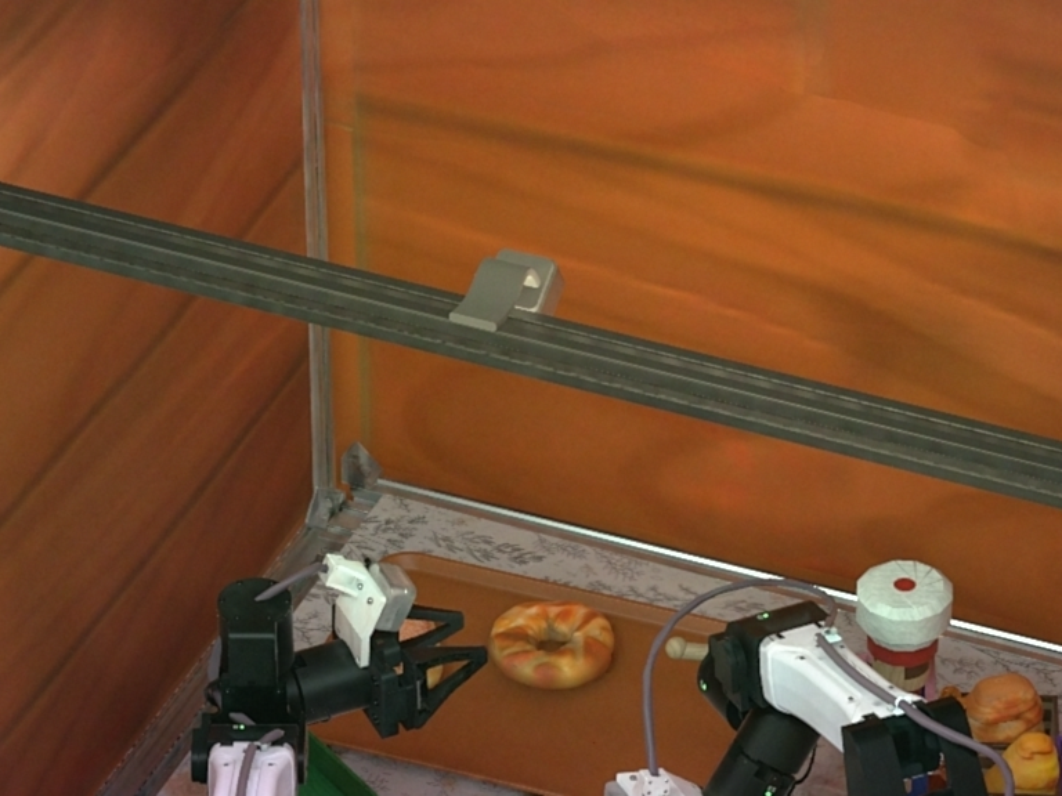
Operator: For a two-finger grasp, how wide is the toy @ (x=900, y=608)?
Robot: ~0.07 meters.
Operator: check: width of the curved bread @ (x=531, y=619) < 0.2 meters? Yes or no?
Robot: Yes.
Operator: Estimate the distance between the camera and the toy @ (x=900, y=608).
Robot: ~4.34 meters.
